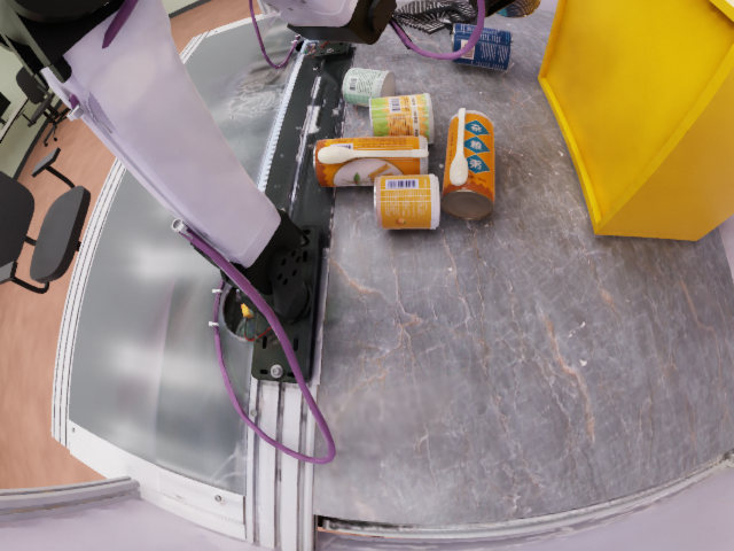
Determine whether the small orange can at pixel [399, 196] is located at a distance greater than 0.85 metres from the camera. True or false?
false
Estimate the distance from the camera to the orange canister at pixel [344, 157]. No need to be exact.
Depth: 0.37 metres.
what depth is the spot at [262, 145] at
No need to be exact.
0.50 metres.
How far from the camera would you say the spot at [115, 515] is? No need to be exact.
Approximately 0.24 metres.
